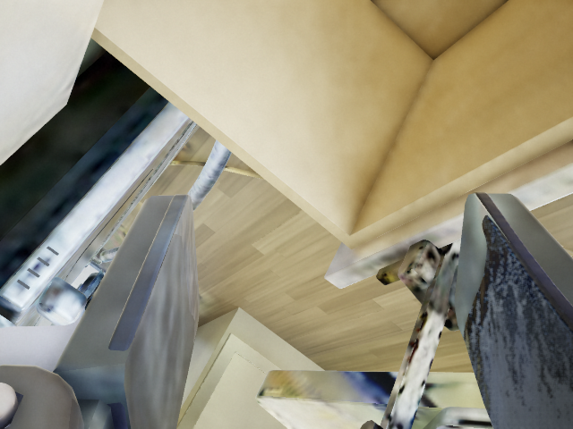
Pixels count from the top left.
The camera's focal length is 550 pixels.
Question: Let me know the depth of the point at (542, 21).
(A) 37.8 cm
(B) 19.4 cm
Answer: (A)

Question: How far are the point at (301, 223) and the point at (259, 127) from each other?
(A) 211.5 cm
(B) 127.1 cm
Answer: (B)

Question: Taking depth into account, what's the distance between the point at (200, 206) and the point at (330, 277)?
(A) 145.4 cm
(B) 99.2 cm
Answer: (A)

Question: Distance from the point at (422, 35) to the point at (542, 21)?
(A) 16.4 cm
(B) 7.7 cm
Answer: (A)

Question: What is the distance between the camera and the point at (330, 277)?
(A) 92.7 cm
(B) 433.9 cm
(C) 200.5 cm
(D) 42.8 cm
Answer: (D)

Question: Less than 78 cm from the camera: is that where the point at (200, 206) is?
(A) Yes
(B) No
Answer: (B)

